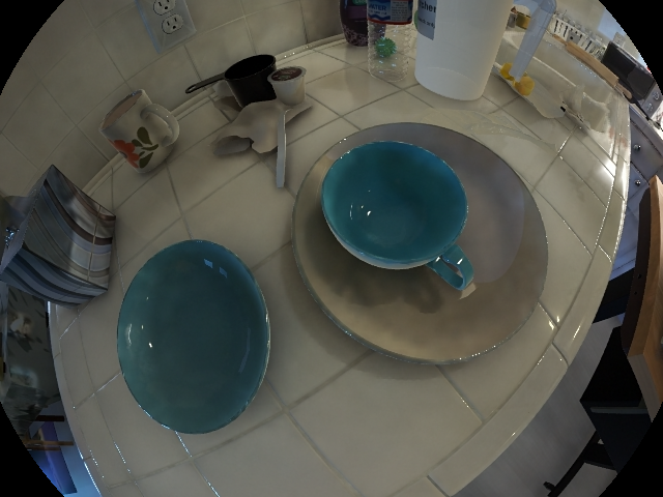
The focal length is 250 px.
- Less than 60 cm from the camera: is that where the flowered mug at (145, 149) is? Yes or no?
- yes
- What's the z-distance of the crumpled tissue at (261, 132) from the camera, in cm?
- 26.4 cm
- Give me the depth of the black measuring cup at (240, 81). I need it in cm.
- 25.8 cm
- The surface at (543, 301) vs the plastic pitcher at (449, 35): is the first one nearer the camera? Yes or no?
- yes
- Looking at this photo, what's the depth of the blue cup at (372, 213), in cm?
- 21.0 cm
